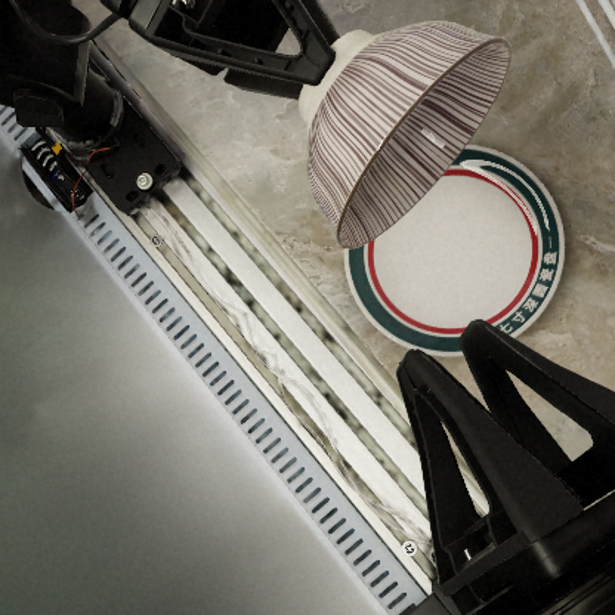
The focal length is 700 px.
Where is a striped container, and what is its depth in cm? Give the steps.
Position in the image: (398, 120)
Opposite edges: (319, 208), (450, 22)
Size in the image = √((450 − 319)² + (208 − 22)²) = 228 px
Actual size ≈ 9.1 cm
Distance = focal length × actual size / size in the image = 700 × 9.1 / 228 = 27.9 cm
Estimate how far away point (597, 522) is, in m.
0.189
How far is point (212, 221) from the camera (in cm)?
63.9
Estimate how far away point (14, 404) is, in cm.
65.8
